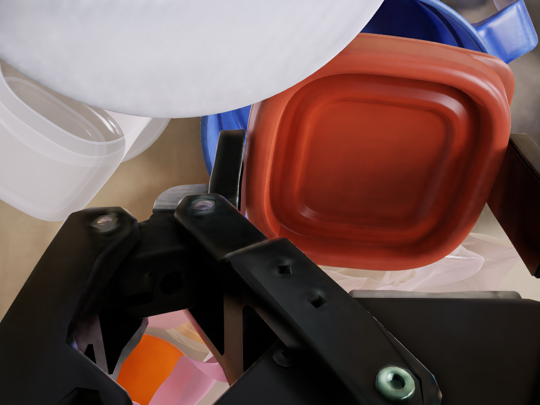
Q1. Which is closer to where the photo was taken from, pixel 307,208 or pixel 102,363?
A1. pixel 102,363

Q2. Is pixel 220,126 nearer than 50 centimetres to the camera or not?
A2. yes

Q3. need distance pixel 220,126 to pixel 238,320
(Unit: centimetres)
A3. ~14.3 centimetres

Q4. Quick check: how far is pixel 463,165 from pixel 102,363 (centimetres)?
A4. ~10.7 centimetres

